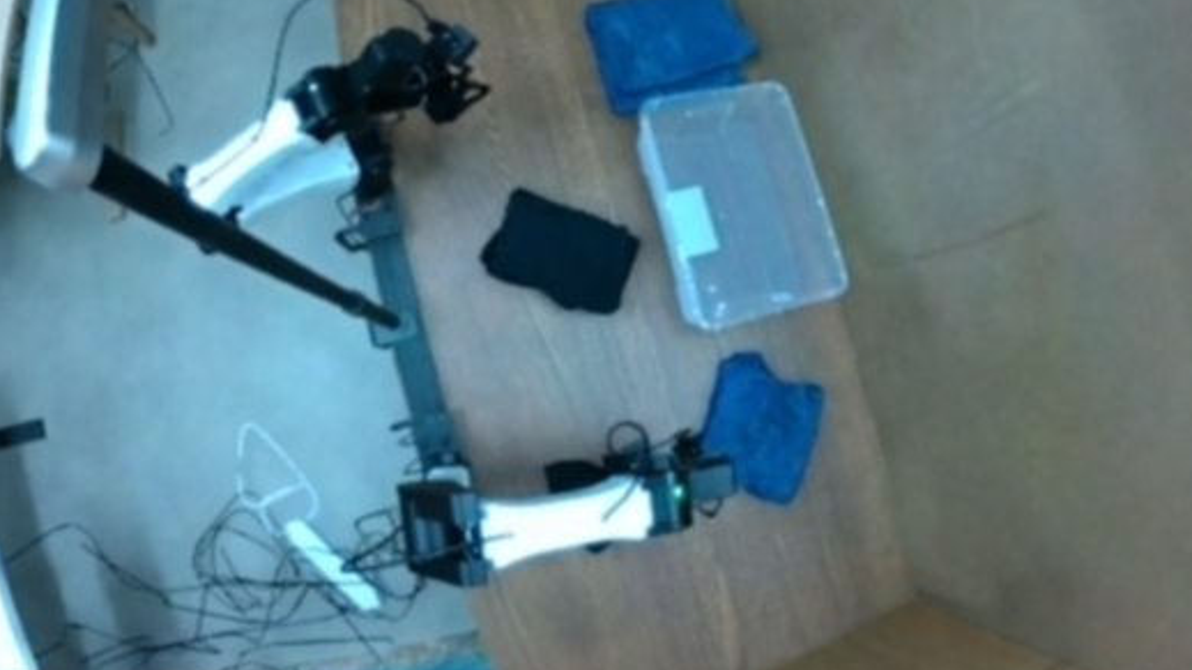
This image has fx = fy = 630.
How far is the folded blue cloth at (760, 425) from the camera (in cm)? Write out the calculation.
Real span ~ 20.3 cm
Edges: (745, 487), (773, 375)
Span in pixels = sqrt((773 - 745)**2 + (487 - 375)**2) = 115 px
Depth = focal length * real span / span in pixels = 630 * 20.3 / 115 = 111.2 cm
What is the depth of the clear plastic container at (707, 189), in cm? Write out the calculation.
Real span ~ 39.0 cm
Edges: (706, 90), (769, 312)
Span in pixels = sqrt((769 - 706)**2 + (312 - 90)**2) = 231 px
Depth = focal length * real span / span in pixels = 630 * 39.0 / 231 = 106.4 cm
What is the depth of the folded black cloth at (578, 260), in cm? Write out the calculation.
Real span ~ 20.8 cm
Edges: (499, 245), (625, 270)
Span in pixels = sqrt((625 - 499)**2 + (270 - 245)**2) = 128 px
Depth = focal length * real span / span in pixels = 630 * 20.8 / 128 = 102.4 cm
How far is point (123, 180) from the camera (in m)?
0.220
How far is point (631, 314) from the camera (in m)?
1.080
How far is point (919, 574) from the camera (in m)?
1.073
